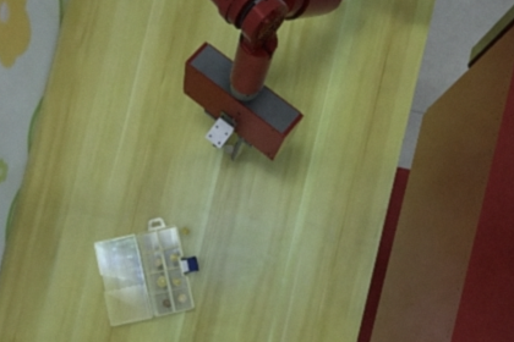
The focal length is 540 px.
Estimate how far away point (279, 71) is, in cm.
89.2
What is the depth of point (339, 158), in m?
0.875
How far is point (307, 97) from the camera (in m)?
0.886
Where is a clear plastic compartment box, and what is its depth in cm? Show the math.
Position in the image: (131, 297)
Edges: (103, 279), (196, 258)
Span in pixels = √((196 - 103)² + (279 - 258)²) = 95 px
Real span ≈ 15.5 cm
Distance from the camera = focal length × real span / span in pixels = 540 × 15.5 / 95 = 88.1 cm
